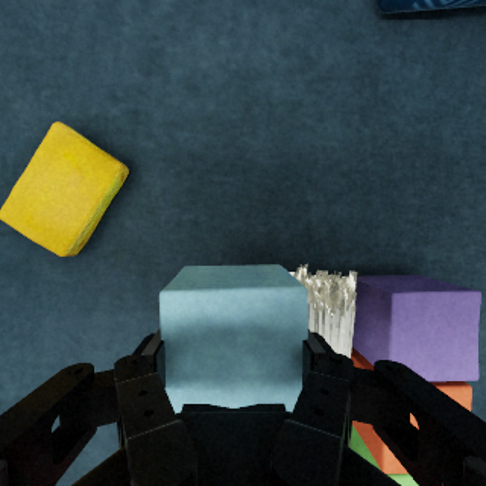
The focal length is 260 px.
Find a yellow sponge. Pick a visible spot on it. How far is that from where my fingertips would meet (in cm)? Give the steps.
Where the fingertips would meet: pixel (233, 341), depth ≈ 14.6 cm
Yellow sponge: pixel (55, 217), depth ≈ 22.8 cm
Forward = object depth - fingertip depth = 22.8 - 14.6 = 8.2 cm
Right of the fingertips ≈ -15.3 cm
Down from the fingertips ≈ -7.6 cm
Distance = sqrt(forward^2 + right^2 + down^2) = sqrt(8.2^2 + (-15.3)^2 + (-7.6)^2) = 18.9 cm
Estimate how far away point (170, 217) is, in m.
0.262
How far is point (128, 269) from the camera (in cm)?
26.4
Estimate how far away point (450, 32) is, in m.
0.256
